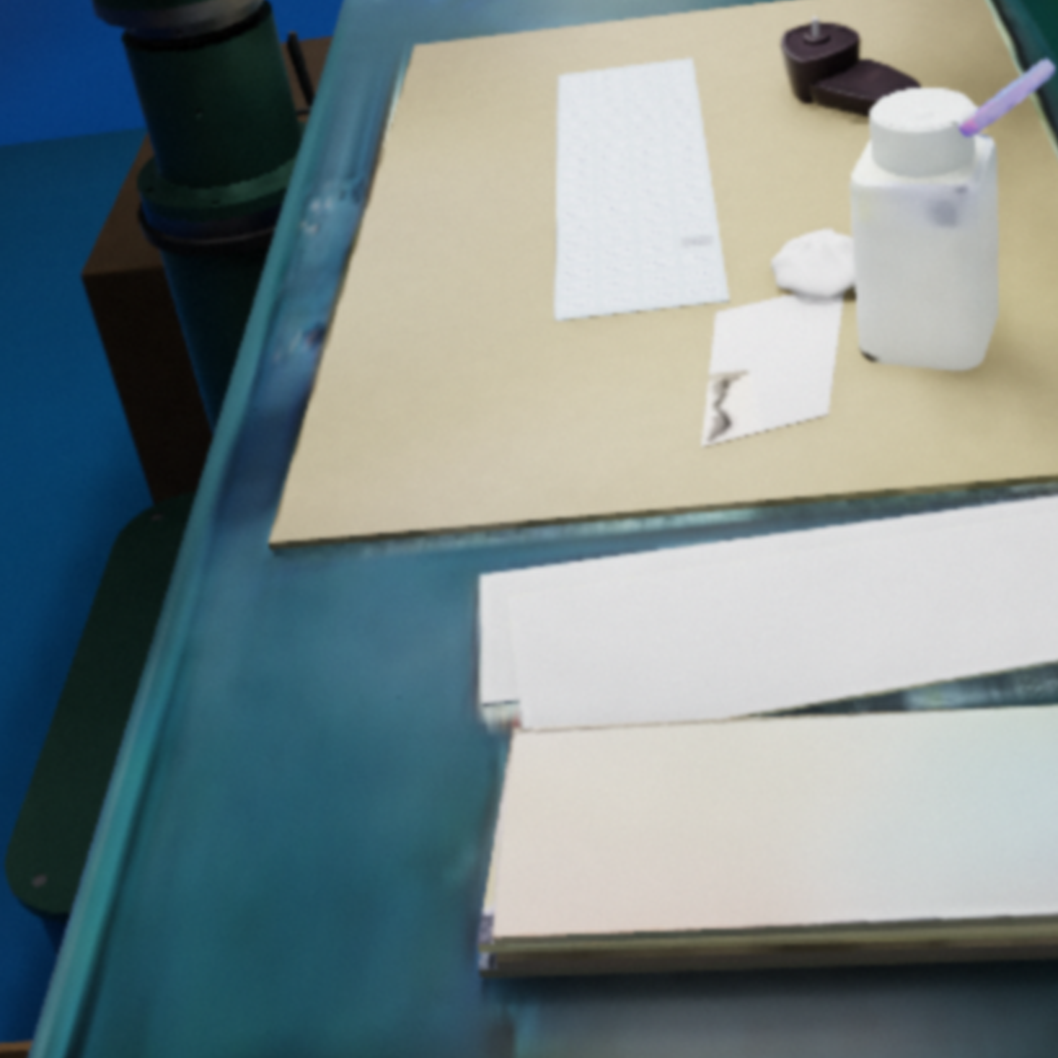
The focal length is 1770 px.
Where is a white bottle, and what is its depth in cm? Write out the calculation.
Position in the image: (906, 270)
Edge pixels: (897, 364), (959, 93)
Span in the image = sqrt((959 - 897)**2 + (364 - 93)**2) = 278 px
Real span ~ 12.4 cm
Depth = focal length * real span / span in the image = 1770 * 12.4 / 278 = 78.9 cm
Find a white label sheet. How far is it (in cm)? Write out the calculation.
Position in the image: (640, 195)
Edge pixels: (556, 199), (710, 179)
Span in the image = sqrt((710 - 556)**2 + (199 - 179)**2) = 155 px
Real span ~ 8.6 cm
Depth = focal length * real span / span in the image = 1770 * 8.6 / 155 = 98.2 cm
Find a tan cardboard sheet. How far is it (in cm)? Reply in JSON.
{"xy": [616, 399], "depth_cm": 81.0}
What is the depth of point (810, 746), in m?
0.584
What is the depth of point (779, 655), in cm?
64.9
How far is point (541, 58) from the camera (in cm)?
116.3
